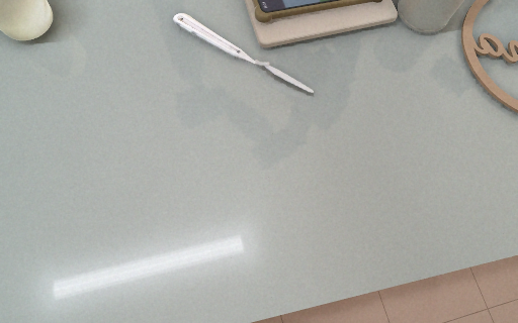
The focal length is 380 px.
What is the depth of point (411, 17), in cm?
45.7
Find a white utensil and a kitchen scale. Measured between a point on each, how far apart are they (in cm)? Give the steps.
White utensil: at (207, 35), depth: about 44.6 cm
Kitchen scale: at (351, 21), depth: about 45.4 cm
Difference in the image plane: about 17.2 cm
Depth difference = 45.4 - 44.6 = 0.8 cm
Straight-line distance = sqrt(difference in the image plane^2 + depth difference^2) = sqrt(17.2^2 + 0.8^2) = 17.2 cm
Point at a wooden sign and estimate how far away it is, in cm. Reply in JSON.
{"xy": [508, 101], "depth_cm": 43.8}
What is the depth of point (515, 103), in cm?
43.8
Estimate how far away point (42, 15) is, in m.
0.423
